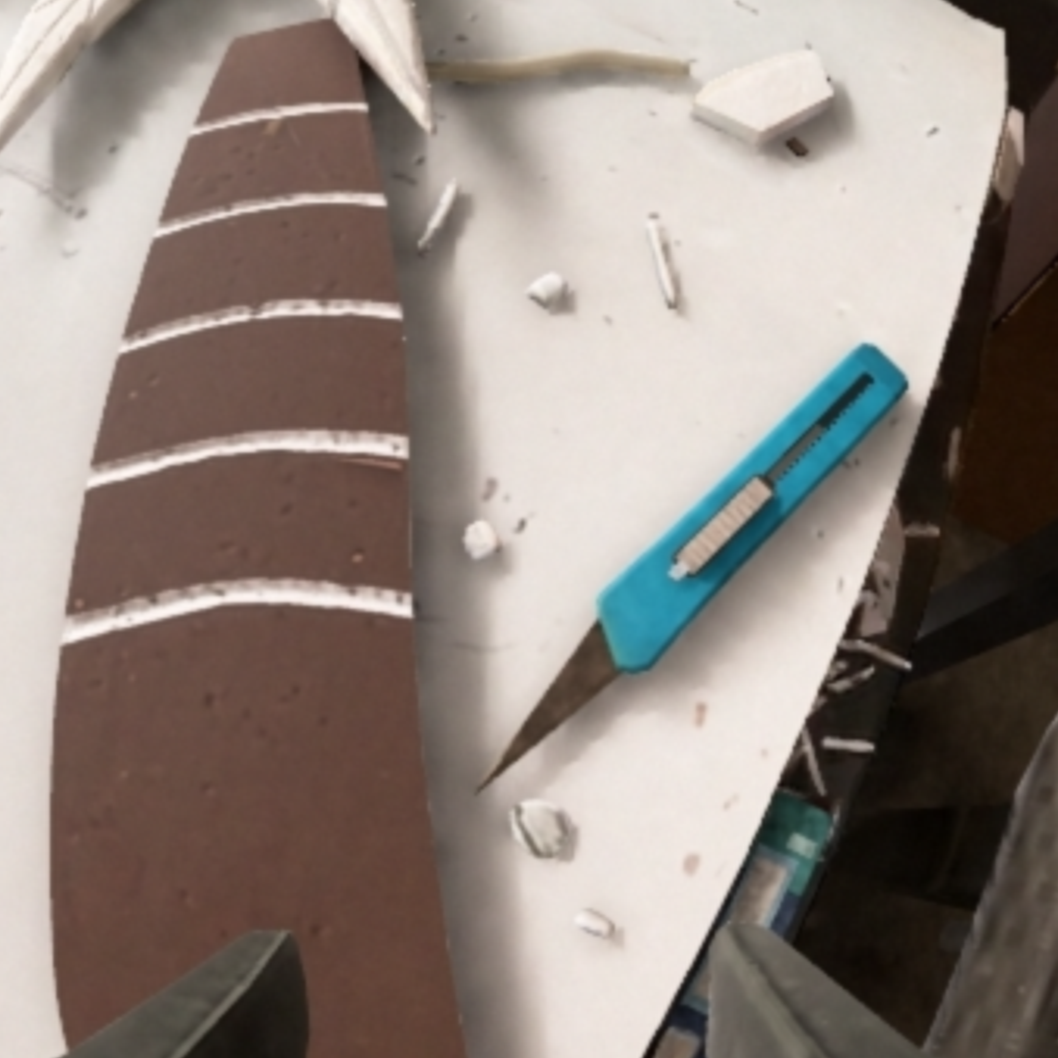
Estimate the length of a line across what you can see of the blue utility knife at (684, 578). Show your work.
True size ~ 2.3 cm
Edge pixels: (652, 546), (708, 601)
Size in pixels = sqrt((708 - 652)**2 + (601 - 546)**2) = 78 px
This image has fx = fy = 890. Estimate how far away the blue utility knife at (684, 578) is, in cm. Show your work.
Distance from the camera = focal length * true size / size in pixels = 890 * 2.3 / 78 = 26.2 cm
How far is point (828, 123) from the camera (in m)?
0.328
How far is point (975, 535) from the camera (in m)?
0.882
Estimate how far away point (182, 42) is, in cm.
31.6
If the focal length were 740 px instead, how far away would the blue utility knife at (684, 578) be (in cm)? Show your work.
Distance from the camera = focal length * true size / size in pixels = 740 * 2.3 / 78 = 21.8 cm
